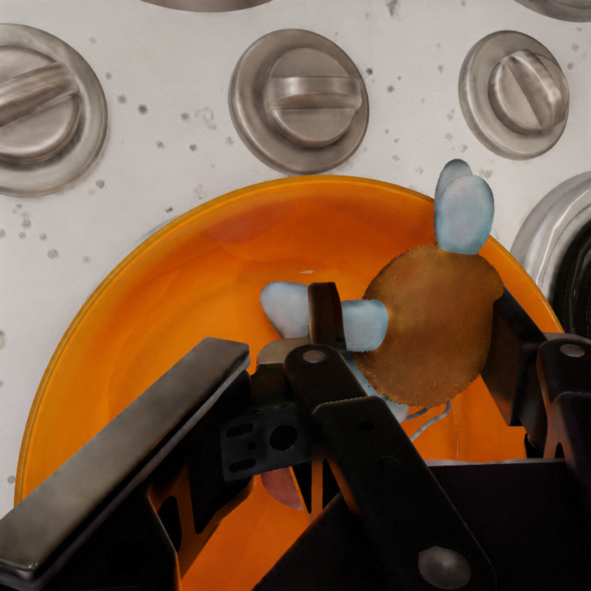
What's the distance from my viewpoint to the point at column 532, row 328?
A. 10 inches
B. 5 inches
B
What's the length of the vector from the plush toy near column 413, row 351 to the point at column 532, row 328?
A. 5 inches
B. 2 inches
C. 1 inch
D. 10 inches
C
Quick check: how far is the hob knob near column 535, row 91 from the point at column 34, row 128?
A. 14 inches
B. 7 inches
B
